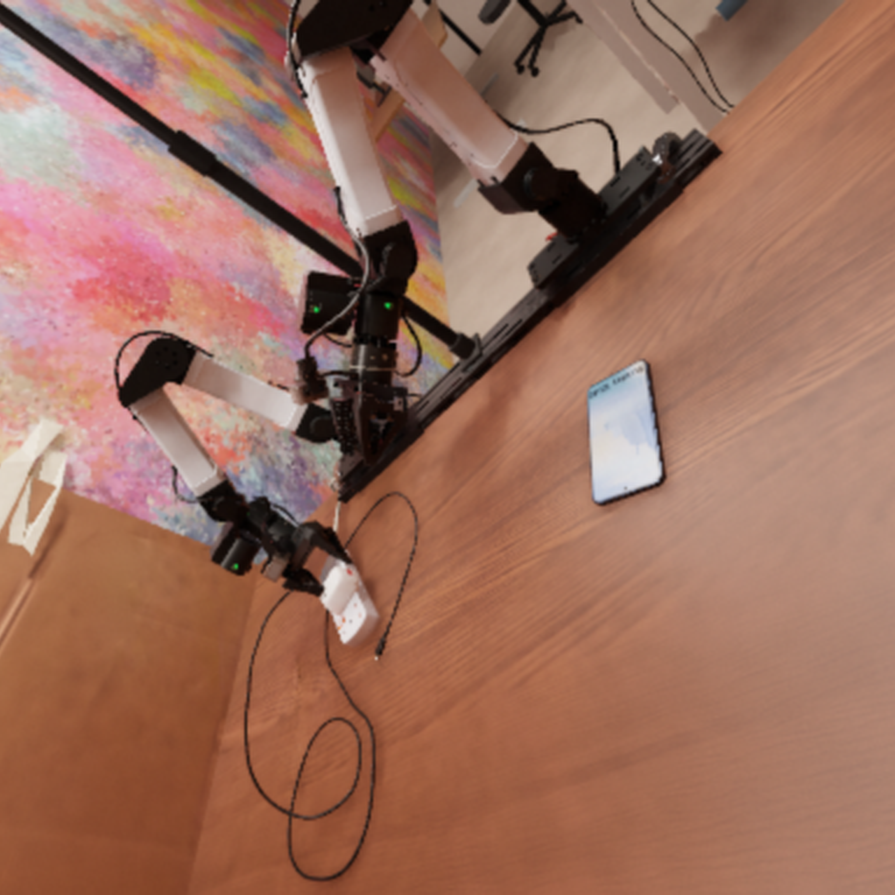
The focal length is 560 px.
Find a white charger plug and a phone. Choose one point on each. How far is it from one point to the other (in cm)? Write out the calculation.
White charger plug: pixel (336, 595), depth ~ 83.2 cm
Phone: pixel (635, 448), depth ~ 55.1 cm
Gap in the image plane ~ 38.8 cm
Depth gap = 83.2 - 55.1 = 28.1 cm
Distance = sqrt(gap in the image plane**2 + depth gap**2) = sqrt(38.8**2 + 28.1**2) = 47.9 cm
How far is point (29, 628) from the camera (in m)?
0.996
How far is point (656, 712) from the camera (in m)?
0.428
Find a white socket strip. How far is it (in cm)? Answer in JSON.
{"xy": [348, 628], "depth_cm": 81.6}
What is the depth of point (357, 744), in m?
0.710
